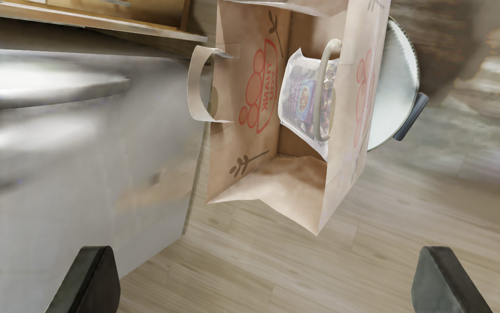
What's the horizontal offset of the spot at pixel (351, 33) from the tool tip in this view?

right by 10 centimetres

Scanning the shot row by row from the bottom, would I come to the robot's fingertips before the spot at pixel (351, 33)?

yes

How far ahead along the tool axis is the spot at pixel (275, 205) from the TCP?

29 centimetres

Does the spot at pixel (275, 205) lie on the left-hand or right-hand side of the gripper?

right

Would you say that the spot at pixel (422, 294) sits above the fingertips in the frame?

no

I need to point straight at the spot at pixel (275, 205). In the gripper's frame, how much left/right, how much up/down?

right by 2 centimetres and down by 18 centimetres

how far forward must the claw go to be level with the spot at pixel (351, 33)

32 centimetres

